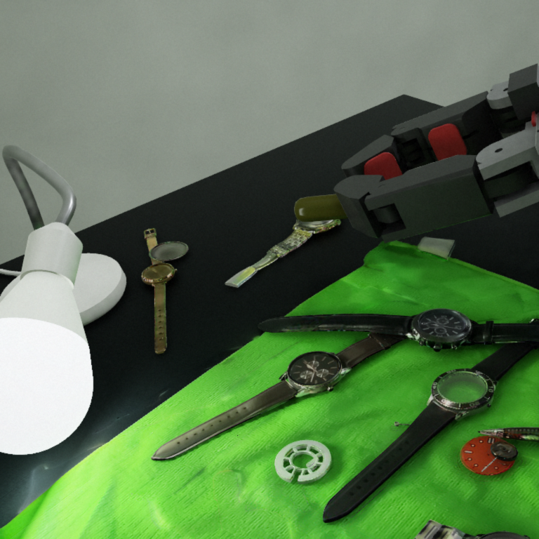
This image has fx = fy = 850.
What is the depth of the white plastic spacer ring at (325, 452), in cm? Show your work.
True size ~ 3.7 cm
Opposite edges: (275, 468), (331, 455)
Apparent size = sqrt((331 - 275)**2 + (468 - 455)**2) = 57 px
Depth = focal length * true size / apparent size = 850 * 3.7 / 57 = 55.2 cm
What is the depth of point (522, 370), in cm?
60.3
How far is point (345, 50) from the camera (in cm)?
158.3
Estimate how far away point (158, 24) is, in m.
1.36
